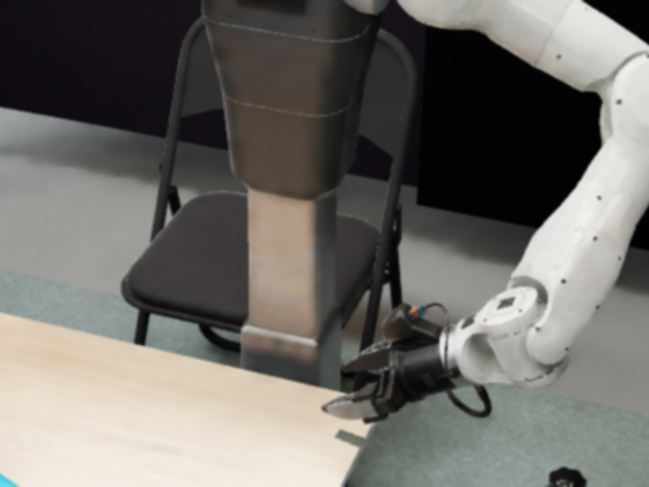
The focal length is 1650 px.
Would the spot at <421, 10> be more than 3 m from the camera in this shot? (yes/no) no
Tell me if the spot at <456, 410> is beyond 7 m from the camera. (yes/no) no
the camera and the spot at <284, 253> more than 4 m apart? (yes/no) no
